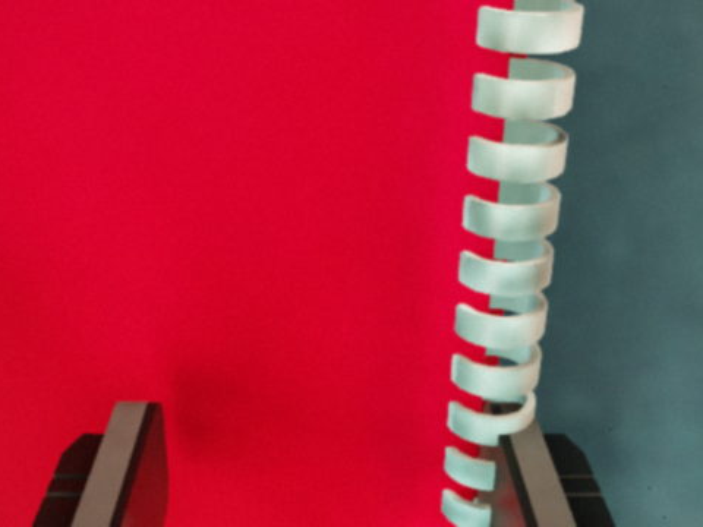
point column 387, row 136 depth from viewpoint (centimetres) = 13.3
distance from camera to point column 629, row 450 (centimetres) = 21.5
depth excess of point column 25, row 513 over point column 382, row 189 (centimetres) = 5.2
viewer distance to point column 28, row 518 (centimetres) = 18.9
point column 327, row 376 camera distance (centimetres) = 15.2
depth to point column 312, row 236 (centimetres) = 14.3
